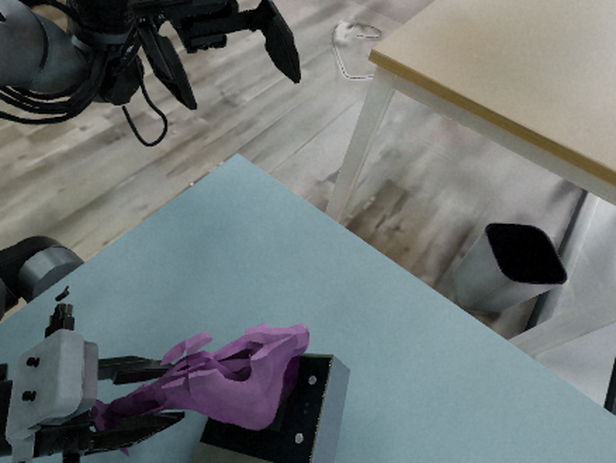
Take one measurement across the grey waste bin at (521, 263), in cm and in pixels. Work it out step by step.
True size ≈ 27.3 cm
Opposite edges: (486, 225), (520, 302)
Size in pixels = √((520 − 486)² + (302 − 225)²) = 84 px
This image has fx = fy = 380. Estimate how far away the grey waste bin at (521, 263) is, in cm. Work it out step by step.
Distance from the camera = focal length × true size ÷ size in pixels = 380 × 27.3 ÷ 84 = 123.5 cm
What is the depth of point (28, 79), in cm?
31.4
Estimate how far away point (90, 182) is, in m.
1.504
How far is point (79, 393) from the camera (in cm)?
21.8
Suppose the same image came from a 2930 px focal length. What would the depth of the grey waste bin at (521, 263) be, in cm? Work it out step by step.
Distance from the camera = focal length × true size ÷ size in pixels = 2930 × 27.3 ÷ 84 = 952.2 cm
